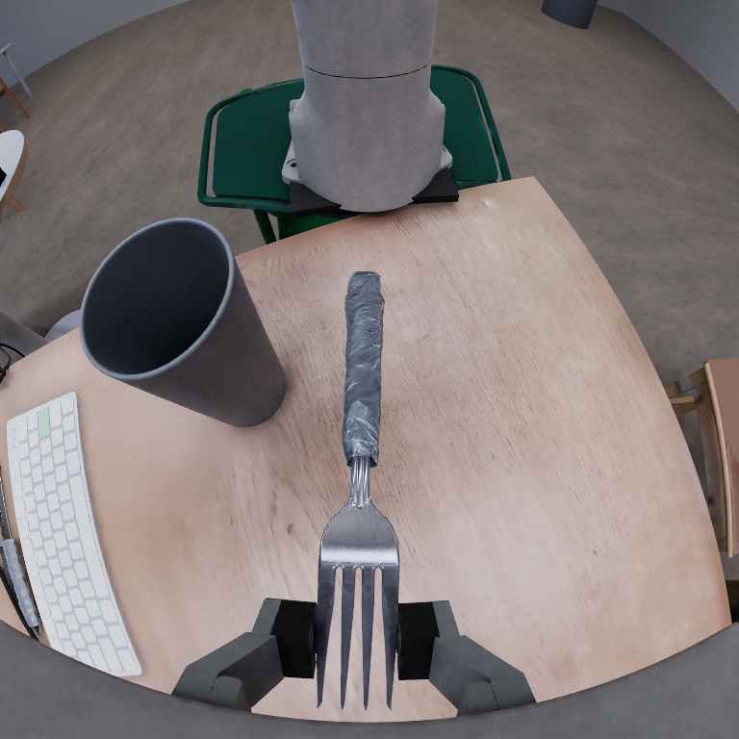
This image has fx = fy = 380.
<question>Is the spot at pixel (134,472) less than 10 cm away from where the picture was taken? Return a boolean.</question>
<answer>false</answer>
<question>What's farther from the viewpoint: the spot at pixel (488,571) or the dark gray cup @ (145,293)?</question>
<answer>spot at pixel (488,571)</answer>
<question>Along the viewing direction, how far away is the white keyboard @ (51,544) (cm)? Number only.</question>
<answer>24.3</answer>
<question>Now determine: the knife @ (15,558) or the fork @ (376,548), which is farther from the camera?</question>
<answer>knife</answer>
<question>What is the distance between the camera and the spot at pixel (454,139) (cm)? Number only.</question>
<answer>42.2</answer>
